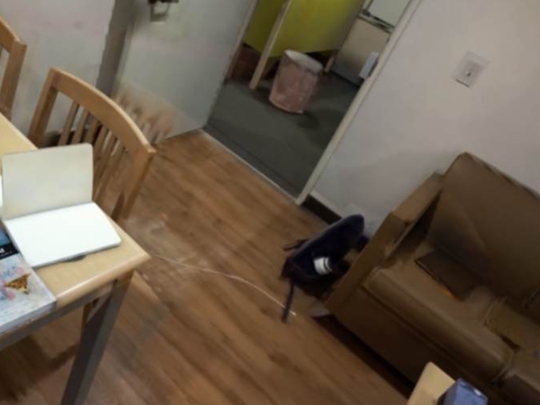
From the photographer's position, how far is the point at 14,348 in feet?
4.920

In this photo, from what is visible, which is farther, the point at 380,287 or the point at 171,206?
the point at 171,206

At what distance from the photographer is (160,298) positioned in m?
1.941

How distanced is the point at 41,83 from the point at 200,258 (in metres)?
1.152

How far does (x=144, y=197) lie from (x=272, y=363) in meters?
1.074

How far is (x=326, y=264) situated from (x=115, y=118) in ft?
4.406

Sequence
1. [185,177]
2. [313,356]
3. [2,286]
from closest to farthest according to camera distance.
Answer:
[2,286] → [313,356] → [185,177]

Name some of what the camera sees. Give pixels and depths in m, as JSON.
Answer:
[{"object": "open white notebook", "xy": [68, 221], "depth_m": 0.971}]

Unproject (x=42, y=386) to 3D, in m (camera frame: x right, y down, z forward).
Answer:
(-0.737, 0.593, 1.451)

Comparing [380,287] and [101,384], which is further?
[380,287]

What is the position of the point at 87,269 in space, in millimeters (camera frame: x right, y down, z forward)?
(-374, 138, 918)

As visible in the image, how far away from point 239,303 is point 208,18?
157.6 centimetres

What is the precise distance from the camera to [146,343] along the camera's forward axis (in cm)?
174.3

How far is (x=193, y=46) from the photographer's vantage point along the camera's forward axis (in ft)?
8.508

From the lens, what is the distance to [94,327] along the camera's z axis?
1.112 meters

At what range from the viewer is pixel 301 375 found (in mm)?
1952

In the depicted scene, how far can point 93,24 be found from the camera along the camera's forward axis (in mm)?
2150

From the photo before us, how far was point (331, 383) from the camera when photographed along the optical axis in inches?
78.34
